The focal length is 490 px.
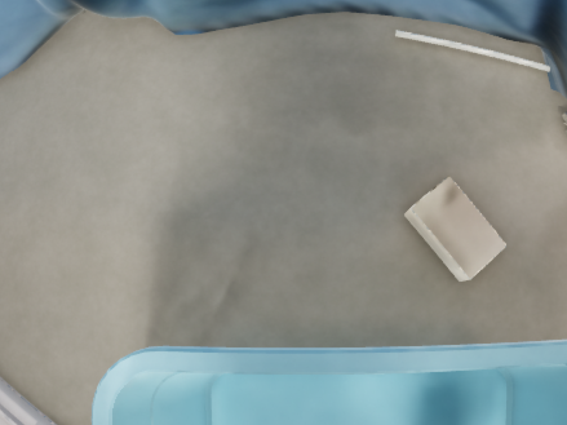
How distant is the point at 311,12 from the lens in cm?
44.0

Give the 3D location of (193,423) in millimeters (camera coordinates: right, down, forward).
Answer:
(-69, 154, 336)

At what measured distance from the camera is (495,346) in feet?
0.711

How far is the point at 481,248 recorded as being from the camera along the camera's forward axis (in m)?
0.362

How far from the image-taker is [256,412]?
0.370m

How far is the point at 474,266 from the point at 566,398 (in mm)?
124

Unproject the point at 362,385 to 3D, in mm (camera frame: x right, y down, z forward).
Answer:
(62, 137, 370)

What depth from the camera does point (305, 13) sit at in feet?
1.445

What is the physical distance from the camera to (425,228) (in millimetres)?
370

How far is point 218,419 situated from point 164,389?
10.8 centimetres

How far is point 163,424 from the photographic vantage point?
0.282 m

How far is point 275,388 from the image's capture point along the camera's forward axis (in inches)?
14.70

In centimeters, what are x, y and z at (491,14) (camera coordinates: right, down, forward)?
(18.8, -18.7, 40.4)

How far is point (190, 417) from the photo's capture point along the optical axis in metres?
0.332
